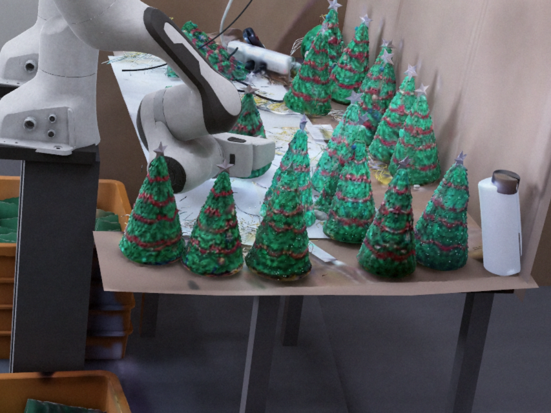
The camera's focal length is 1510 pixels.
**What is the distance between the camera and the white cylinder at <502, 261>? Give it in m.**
~2.57 metres

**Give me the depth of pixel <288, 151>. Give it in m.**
~2.65 metres

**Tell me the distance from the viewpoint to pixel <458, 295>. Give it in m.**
~4.25 metres

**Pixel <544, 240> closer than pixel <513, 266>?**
no

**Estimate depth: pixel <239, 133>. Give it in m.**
~2.80 metres

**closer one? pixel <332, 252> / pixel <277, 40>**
pixel <332, 252>

